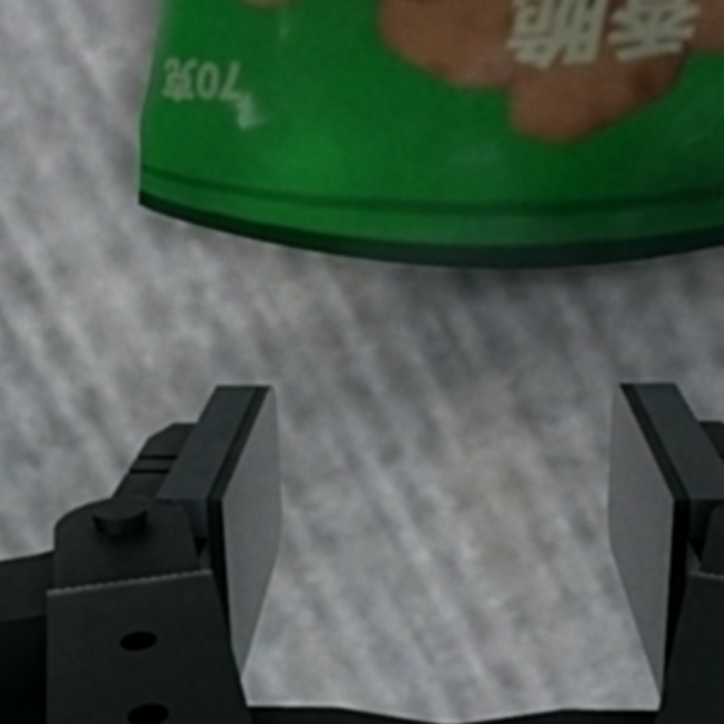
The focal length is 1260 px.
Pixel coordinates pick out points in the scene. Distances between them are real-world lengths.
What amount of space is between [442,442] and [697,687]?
12.6 cm

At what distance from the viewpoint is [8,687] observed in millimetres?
110

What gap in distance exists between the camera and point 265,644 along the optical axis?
0.702 feet

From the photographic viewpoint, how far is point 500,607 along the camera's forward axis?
21.0 cm

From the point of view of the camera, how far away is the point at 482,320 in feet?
0.647

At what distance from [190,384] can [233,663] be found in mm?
124

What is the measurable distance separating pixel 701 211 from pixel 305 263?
60mm

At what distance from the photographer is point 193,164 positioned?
181mm

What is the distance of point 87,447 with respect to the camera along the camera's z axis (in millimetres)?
207

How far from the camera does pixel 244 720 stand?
76 mm

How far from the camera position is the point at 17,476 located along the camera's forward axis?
0.684 ft

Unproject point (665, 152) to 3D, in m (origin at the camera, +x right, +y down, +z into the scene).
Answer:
(0.041, -0.028, 0.171)

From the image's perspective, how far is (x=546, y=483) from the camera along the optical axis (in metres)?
0.204

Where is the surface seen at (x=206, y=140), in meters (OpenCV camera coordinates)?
(-0.022, -0.031, 0.177)

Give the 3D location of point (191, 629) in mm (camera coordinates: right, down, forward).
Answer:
(-12, 18, 86)
